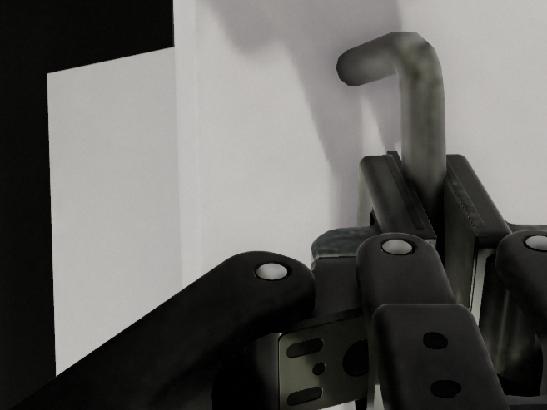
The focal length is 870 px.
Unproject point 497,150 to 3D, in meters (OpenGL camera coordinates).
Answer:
(0.050, 0.012, -0.199)

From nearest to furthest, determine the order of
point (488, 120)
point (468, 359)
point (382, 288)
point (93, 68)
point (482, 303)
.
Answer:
point (468, 359) → point (382, 288) → point (482, 303) → point (488, 120) → point (93, 68)

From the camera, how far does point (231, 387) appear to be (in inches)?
5.22

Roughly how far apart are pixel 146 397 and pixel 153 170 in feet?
2.11

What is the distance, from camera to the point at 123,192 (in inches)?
29.97

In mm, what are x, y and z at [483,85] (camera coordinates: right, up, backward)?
(47, 27, -197)

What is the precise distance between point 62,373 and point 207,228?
79 millimetres

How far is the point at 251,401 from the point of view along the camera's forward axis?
126 mm

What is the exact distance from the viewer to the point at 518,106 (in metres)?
0.20

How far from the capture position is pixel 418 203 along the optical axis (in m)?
0.15

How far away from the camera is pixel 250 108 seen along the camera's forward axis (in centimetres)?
18.0

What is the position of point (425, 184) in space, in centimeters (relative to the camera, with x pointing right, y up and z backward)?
(2.7, 0.4, -15.6)

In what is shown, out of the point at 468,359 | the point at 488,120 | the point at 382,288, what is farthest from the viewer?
the point at 488,120

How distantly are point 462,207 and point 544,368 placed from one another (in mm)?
39

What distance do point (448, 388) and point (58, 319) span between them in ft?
2.58

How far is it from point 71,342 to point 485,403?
77.4cm

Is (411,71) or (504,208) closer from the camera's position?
(411,71)

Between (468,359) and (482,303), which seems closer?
(468,359)

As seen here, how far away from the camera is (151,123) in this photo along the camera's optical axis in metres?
0.73

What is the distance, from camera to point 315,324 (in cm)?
12.1

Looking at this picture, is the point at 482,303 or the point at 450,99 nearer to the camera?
the point at 482,303

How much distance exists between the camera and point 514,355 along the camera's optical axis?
0.13 metres
